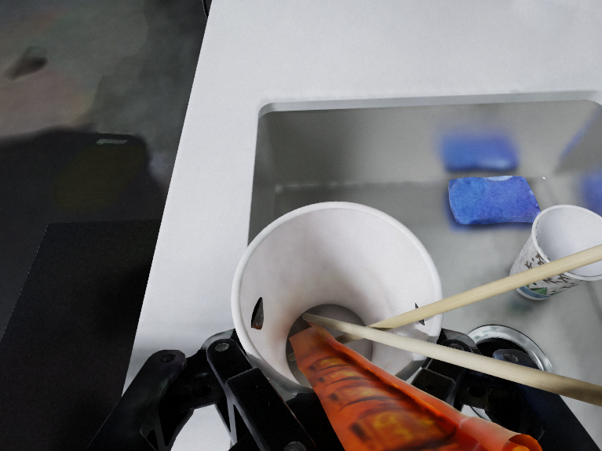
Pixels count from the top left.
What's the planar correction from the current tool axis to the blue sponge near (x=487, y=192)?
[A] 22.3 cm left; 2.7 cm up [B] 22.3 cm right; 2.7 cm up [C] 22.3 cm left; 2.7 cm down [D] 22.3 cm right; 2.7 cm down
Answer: D
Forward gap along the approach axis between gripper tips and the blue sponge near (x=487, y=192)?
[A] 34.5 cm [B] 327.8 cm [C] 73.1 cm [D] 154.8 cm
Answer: A
